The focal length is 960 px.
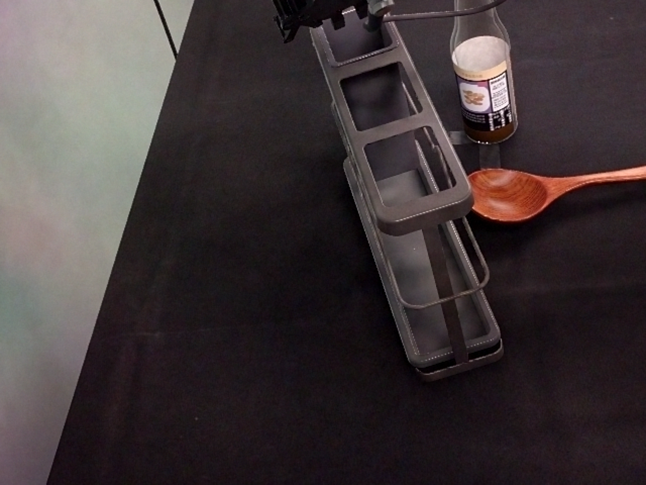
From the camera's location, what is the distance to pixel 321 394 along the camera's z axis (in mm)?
690

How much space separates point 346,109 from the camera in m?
0.644

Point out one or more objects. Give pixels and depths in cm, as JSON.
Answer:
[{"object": "wooden spoon", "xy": [494, 195], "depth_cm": 77.6}, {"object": "bottle", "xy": [490, 59], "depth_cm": 75.6}, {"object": "utensil holder", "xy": [445, 201], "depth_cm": 56.5}]

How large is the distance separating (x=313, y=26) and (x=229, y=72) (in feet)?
1.302

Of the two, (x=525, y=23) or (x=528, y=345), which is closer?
(x=528, y=345)

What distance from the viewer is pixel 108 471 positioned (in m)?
0.689

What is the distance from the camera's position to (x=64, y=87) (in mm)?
1410

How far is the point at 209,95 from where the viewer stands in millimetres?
966

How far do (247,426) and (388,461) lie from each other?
0.353 feet

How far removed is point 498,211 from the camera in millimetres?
764

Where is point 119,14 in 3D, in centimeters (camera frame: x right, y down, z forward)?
(-34.6, -38.7, 164.0)

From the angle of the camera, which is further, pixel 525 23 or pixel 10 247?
pixel 10 247

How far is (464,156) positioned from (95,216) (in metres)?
0.800

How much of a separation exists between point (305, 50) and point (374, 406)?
440mm

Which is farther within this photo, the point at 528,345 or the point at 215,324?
the point at 215,324

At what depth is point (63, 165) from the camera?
1382mm

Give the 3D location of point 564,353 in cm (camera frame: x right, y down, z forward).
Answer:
(16.7, 7.6, 66.6)

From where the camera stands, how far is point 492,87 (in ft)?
2.548
